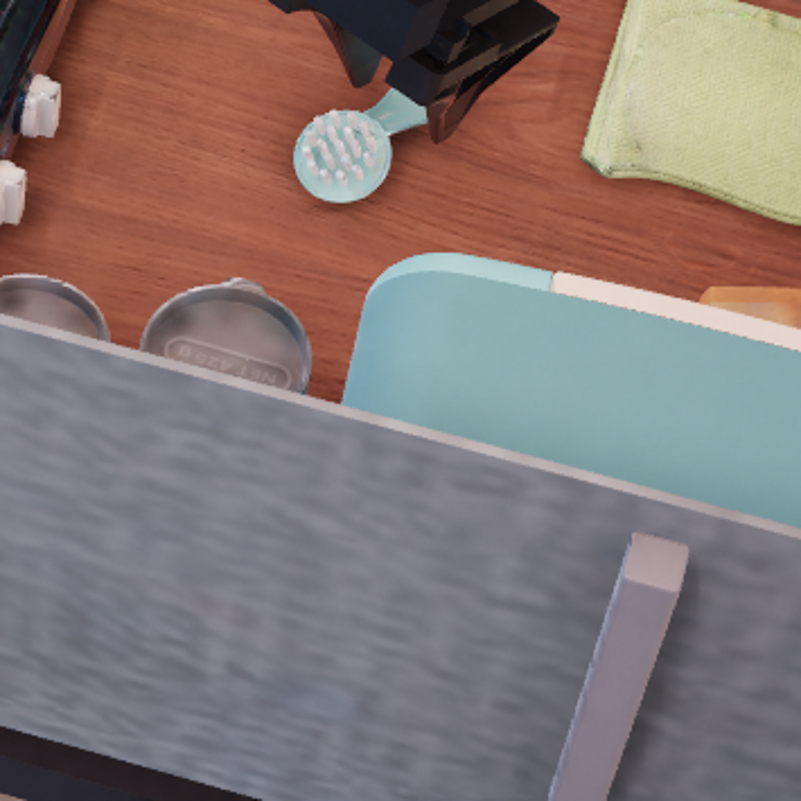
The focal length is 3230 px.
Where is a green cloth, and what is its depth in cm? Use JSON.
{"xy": [743, 89], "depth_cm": 139.5}
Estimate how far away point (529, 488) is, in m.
1.073
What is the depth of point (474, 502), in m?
1.090
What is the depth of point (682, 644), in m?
1.126
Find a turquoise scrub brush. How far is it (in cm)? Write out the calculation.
Pixel: (321, 159)
Edges: (321, 115), (390, 167)
Size in the image = sqrt((390 - 321)^2 + (167 - 115)^2) = 86 px
Physical size: about 3.9 cm
Distance from the camera = focal length * physical size / size in the image = 3230 * 3.9 / 86 = 146.5 cm
